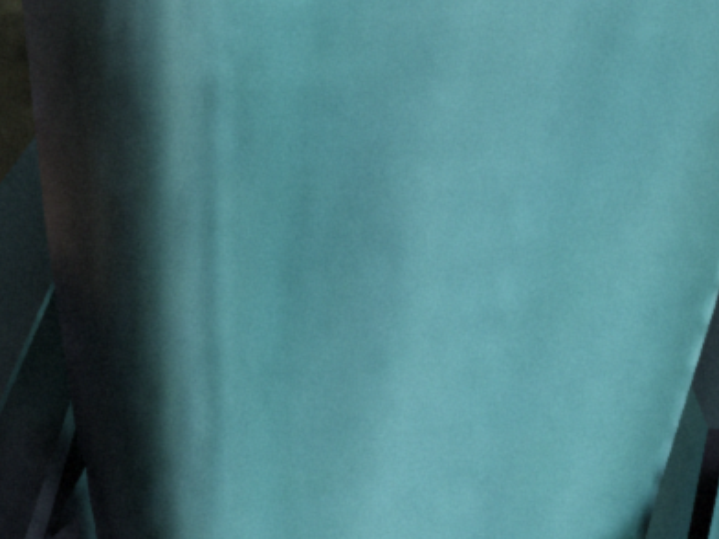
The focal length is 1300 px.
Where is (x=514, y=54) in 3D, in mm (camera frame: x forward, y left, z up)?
(29, -3, 5)

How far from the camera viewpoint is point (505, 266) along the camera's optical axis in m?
0.033

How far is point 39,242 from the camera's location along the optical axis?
0.053 metres

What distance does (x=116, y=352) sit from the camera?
3.4 centimetres

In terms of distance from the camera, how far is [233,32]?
26mm

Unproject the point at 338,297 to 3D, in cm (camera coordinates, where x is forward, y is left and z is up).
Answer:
(3.2, 0.1, -0.1)

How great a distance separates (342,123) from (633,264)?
1.1cm

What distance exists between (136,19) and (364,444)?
0.015m

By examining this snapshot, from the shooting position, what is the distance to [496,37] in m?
0.028

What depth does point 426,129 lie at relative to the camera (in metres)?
0.029

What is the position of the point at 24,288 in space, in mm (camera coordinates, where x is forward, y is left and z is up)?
(50, 13, -1)

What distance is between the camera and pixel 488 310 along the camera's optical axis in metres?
0.034

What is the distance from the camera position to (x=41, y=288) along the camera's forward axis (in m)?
0.050

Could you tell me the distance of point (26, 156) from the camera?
6.1cm
